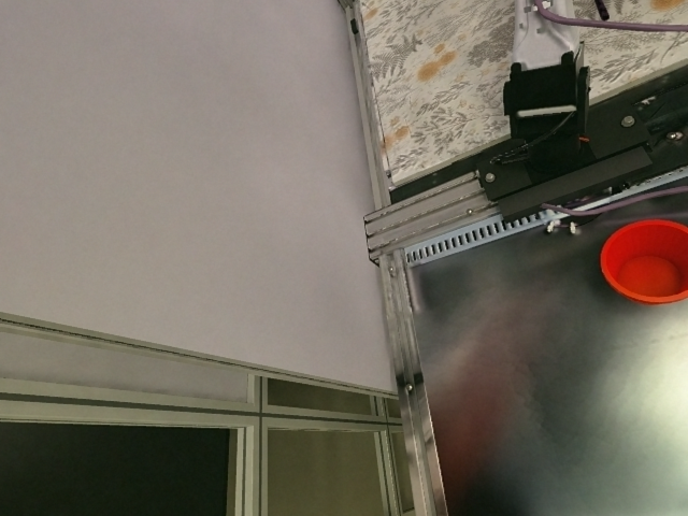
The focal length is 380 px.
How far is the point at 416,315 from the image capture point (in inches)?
23.11

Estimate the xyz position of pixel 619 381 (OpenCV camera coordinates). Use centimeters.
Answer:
(30.8, 13.7, 42.8)

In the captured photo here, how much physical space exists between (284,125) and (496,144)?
1.140ft

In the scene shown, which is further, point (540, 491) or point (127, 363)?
point (127, 363)

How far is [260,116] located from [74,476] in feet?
3.240

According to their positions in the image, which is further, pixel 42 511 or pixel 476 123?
pixel 42 511

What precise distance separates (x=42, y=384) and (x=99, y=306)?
30.6 cm

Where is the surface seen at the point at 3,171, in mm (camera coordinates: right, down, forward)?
(-205, -52, 231)

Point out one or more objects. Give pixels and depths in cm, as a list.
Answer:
- red round container (644, 278): 44.5 cm

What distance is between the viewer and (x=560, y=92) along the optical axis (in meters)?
0.426

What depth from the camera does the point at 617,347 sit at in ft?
1.442

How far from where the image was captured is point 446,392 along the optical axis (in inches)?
20.58

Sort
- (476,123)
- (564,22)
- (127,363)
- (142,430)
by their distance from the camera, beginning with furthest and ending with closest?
1. (142,430)
2. (476,123)
3. (127,363)
4. (564,22)

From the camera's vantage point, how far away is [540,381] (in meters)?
0.469

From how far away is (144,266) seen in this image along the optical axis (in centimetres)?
29.1

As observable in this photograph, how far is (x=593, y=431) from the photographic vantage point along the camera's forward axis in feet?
1.391

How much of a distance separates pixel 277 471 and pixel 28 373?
1231 millimetres

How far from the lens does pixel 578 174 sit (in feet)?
1.680
